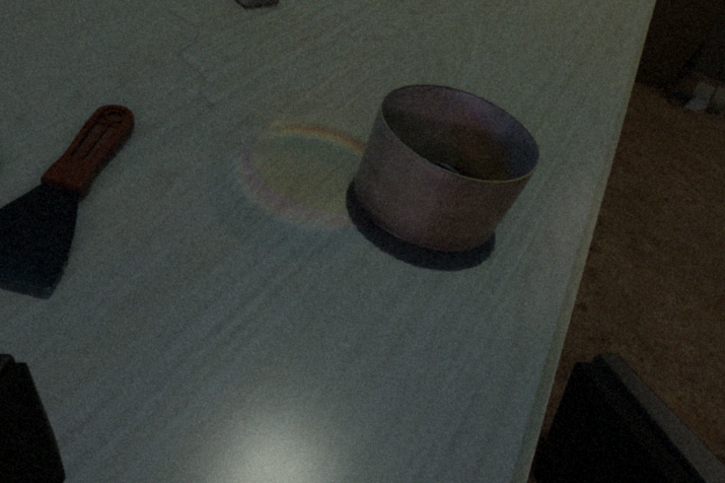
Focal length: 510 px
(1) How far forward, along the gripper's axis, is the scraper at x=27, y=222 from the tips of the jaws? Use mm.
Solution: 207 mm
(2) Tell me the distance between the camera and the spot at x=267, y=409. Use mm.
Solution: 252 mm
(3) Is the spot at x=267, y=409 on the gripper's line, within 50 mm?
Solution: No
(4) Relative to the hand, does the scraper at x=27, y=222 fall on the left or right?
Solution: Left
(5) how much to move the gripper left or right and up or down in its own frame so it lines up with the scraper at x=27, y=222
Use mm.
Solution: Left: 154 mm / down: 54 mm
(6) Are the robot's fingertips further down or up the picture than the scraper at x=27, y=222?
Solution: Down
